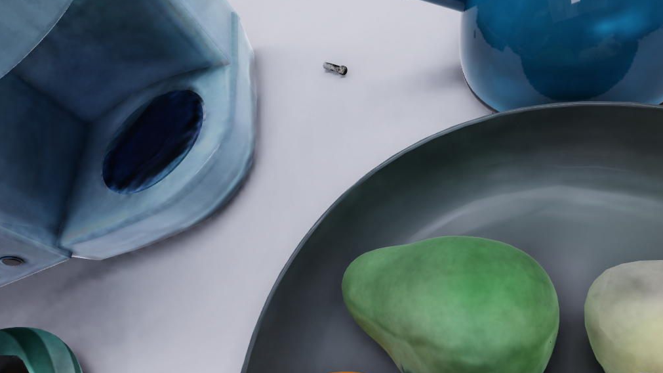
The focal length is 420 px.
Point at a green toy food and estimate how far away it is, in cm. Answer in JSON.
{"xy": [465, 361], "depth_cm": 12.9}
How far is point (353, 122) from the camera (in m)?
0.278
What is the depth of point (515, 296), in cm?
13.0
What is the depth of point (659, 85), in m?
0.189
